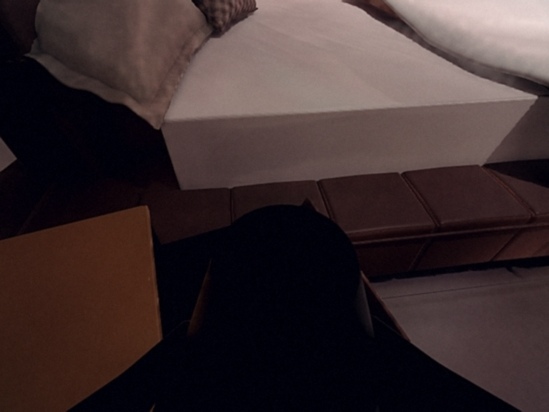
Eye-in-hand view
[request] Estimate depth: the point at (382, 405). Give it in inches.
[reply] 4 in
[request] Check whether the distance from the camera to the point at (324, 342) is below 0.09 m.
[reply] yes
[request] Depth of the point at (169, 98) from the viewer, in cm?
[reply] 61 cm
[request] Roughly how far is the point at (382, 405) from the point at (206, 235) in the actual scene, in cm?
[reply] 40 cm
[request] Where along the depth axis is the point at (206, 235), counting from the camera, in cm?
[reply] 46 cm
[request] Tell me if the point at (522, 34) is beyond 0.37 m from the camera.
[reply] yes
